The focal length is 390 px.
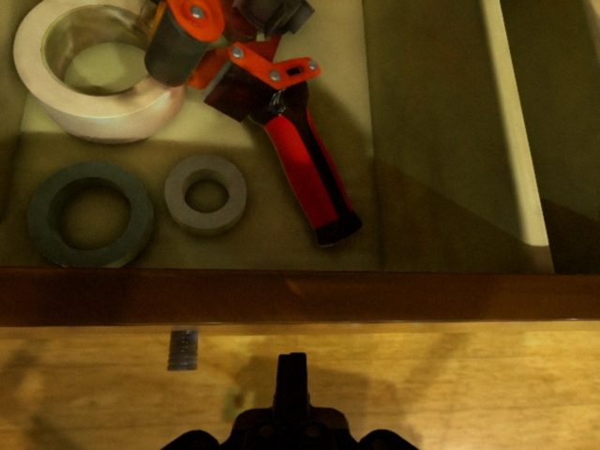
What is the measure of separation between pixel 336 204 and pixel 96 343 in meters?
0.915

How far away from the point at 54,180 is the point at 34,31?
10.7cm

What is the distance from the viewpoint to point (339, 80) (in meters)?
0.357

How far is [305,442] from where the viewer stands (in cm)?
10.9

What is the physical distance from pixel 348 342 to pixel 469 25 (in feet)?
3.180

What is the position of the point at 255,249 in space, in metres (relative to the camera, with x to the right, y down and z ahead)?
(-0.034, 0.019, 0.299)

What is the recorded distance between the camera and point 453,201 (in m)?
0.218

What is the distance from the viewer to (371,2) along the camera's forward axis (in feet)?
1.183

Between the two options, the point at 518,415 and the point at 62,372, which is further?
the point at 518,415

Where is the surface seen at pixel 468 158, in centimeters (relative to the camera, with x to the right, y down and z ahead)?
(8.8, -3.5, 20.6)

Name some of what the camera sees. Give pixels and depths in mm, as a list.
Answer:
- red packing tape gun [226,73]: 258 mm

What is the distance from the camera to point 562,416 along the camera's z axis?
112.5 cm

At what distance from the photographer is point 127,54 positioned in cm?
32.5

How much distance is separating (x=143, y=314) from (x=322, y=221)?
0.624ft

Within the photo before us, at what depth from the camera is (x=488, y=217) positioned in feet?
0.617

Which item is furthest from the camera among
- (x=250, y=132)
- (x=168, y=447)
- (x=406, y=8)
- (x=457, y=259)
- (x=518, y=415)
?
(x=518, y=415)

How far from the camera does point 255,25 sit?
0.335 m

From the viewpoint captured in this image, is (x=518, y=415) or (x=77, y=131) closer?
(x=77, y=131)
